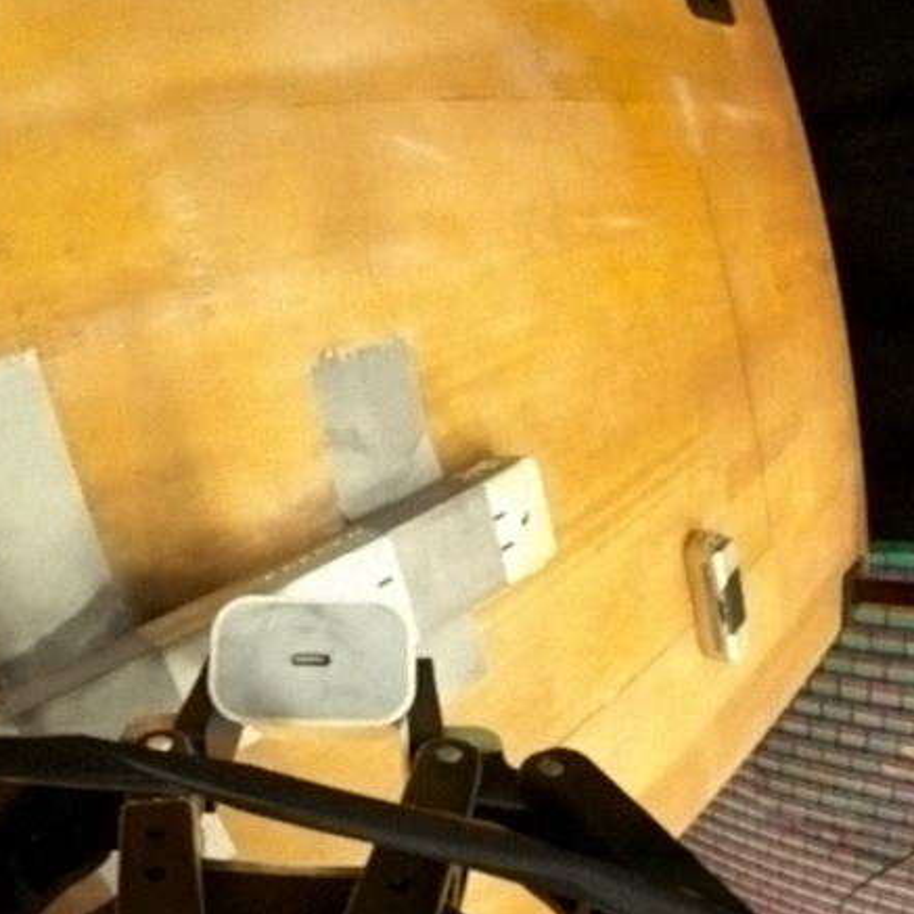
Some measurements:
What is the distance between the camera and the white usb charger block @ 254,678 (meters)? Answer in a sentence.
From where the picture was taken, the white usb charger block @ 254,678 is about 0.147 meters away.
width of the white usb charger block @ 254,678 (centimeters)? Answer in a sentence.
A gripper closing on the white usb charger block @ 254,678 needs an opening of about 4.1 centimeters.
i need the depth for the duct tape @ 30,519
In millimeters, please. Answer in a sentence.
The range from the camera to the duct tape @ 30,519 is 208 millimeters.
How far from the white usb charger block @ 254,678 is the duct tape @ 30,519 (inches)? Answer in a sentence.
The white usb charger block @ 254,678 lies at a distance from the duct tape @ 30,519 of about 4.0 inches.
